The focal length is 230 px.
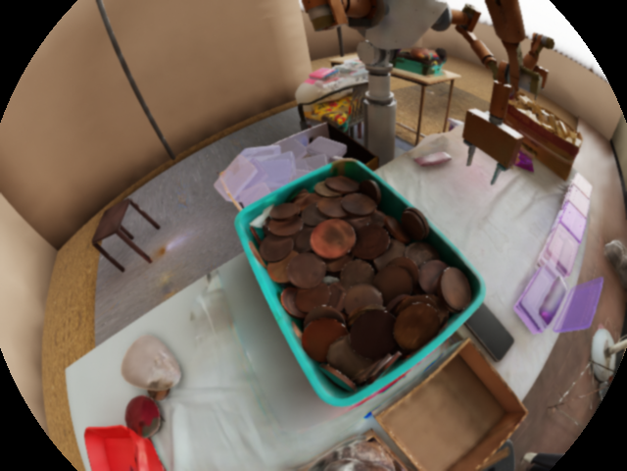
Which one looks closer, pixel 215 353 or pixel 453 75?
pixel 215 353

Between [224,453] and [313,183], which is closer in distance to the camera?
[224,453]

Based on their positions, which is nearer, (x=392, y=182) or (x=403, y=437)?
(x=403, y=437)

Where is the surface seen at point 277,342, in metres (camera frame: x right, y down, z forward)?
(-0.075, 0.226, 0.443)

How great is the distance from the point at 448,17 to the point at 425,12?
19.2cm

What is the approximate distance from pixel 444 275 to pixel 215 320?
500 mm

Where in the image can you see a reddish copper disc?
(323,239)

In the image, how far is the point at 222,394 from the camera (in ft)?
1.249

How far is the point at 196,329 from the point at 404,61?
6.643 ft

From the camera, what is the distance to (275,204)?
1.889 ft

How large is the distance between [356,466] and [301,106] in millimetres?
1753

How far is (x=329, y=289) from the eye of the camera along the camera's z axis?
16.86 inches

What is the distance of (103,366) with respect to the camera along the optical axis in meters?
0.418

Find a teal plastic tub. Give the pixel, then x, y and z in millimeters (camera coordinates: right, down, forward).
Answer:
(338, 397), at (38, 247, 287)

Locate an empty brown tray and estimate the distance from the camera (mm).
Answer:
(441, 426), 278 mm

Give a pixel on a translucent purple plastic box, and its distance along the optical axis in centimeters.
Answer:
[536,296], 33.0 centimeters

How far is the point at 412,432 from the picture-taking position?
28.5cm

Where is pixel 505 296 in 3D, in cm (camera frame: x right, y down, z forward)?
(44.6, 14.3, 39.0)

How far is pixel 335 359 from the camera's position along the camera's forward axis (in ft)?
1.115

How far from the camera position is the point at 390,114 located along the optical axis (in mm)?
915

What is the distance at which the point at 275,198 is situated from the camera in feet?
1.859
